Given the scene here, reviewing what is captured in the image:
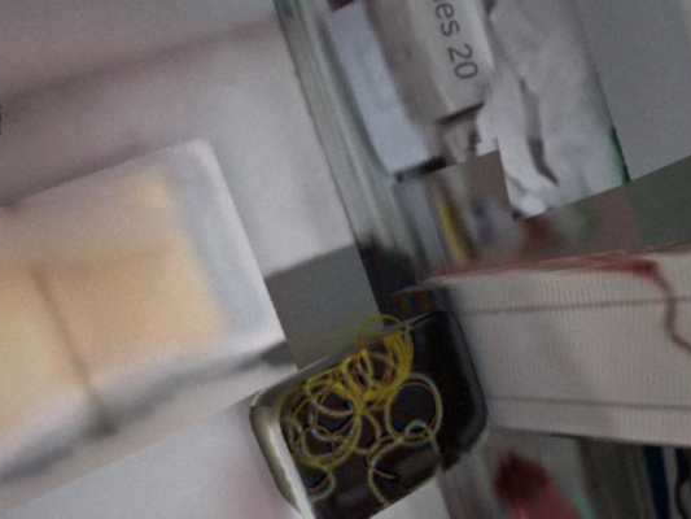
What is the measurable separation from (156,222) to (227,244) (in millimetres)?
28

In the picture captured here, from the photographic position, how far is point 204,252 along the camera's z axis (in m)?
0.319

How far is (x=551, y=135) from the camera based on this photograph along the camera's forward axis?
389mm

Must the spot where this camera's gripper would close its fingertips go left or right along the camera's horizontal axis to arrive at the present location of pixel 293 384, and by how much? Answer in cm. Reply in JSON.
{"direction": "right", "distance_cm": 5.4}

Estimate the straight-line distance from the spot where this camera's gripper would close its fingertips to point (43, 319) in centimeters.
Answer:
9.4

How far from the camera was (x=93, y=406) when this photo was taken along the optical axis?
0.962 ft

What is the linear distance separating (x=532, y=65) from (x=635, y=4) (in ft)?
0.212

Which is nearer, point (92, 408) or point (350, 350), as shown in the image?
point (92, 408)

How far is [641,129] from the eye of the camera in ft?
1.324

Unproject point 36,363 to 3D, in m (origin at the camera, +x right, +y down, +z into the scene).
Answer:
(-0.099, 0.033, 0.285)

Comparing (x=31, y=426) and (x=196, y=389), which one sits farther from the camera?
(x=196, y=389)

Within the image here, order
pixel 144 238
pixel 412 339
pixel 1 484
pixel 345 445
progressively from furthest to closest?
pixel 412 339 > pixel 345 445 > pixel 144 238 > pixel 1 484

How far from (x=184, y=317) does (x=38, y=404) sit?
5.7 centimetres

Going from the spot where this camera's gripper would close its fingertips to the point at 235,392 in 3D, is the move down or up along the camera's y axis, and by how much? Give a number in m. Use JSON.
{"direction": "down", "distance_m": 0.024}

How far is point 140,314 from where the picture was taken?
305mm

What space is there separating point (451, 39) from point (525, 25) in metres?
0.032

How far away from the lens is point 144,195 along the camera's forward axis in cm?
31.0

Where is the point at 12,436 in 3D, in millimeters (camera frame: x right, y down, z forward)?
(-104, 55, 279)

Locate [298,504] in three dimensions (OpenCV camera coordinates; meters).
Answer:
(-0.018, 0.093, 0.341)

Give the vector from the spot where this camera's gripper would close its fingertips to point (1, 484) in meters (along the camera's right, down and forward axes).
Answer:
(-0.033, 0.046, 0.079)

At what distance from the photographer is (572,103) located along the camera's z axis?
390 millimetres

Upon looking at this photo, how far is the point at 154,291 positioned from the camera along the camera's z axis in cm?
30.8

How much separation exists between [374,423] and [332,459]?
0.087ft

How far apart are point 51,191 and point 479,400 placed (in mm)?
196

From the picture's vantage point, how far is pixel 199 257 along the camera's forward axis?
31.8 centimetres

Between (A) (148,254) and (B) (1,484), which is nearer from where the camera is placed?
(B) (1,484)

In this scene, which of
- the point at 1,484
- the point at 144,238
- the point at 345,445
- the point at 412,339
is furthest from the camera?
the point at 412,339
